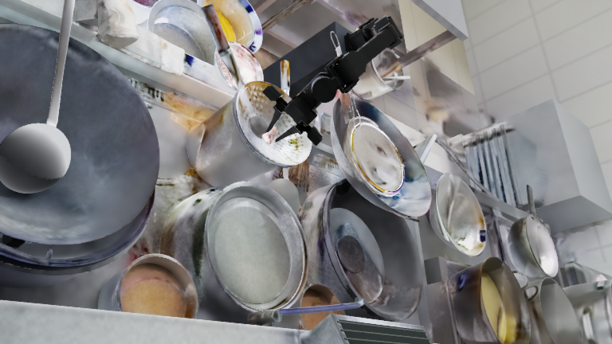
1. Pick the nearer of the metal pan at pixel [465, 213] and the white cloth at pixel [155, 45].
the white cloth
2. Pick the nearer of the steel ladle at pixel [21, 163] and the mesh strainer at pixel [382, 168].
the steel ladle
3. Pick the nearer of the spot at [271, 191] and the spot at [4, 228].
the spot at [4, 228]
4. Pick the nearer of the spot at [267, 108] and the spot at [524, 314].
the spot at [267, 108]
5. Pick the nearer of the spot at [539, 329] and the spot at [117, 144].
the spot at [117, 144]
